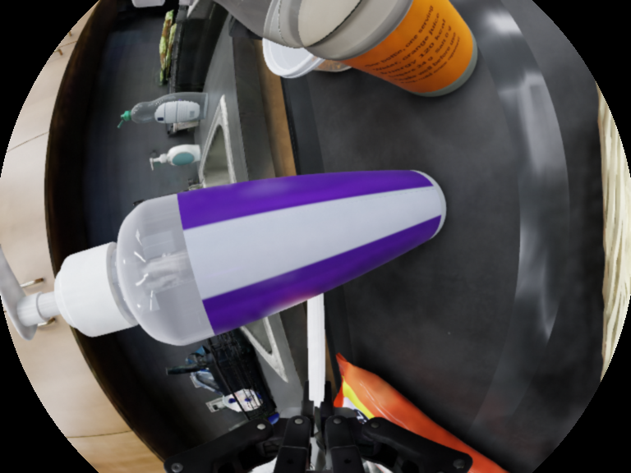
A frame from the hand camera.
Q1. Please tell me whether the black dish rack @ column 239, row 360 or the purple bottle @ column 346, row 218 is farther from the camera.
Options: the black dish rack | the purple bottle
A1. the black dish rack

Q2. What is the distance between the camera and the clear dish soap bottle @ column 185, row 107?
Options: 635 millimetres | 412 millimetres
A2. 412 millimetres

Q3. Need to know if the point at column 454, row 101 is further from the camera than the point at column 213, row 17.
Options: No | Yes
A3. No

Q4. Distance of the point at column 333, row 331 from the lens?
Options: 558 millimetres | 258 millimetres | 119 millimetres
A4. 258 millimetres

Q5. What distance is the point at column 301, row 378 from the camera at?
Options: 303 millimetres | 78 millimetres | 153 millimetres
A5. 303 millimetres

Q6. What distance is the point at column 514, row 95 from the camera at?
Options: 97 millimetres | 62 millimetres
A6. 62 millimetres

Q7. Where along the depth axis is the point at column 476, row 174, counting from the camera?
Options: 95 millimetres | 433 millimetres | 203 millimetres | 45 millimetres
A7. 95 millimetres

Q8. Compute the depth of the point at column 490, row 361 in camera coordinates.
Options: 99 millimetres | 45 millimetres | 478 millimetres | 218 millimetres
A8. 99 millimetres

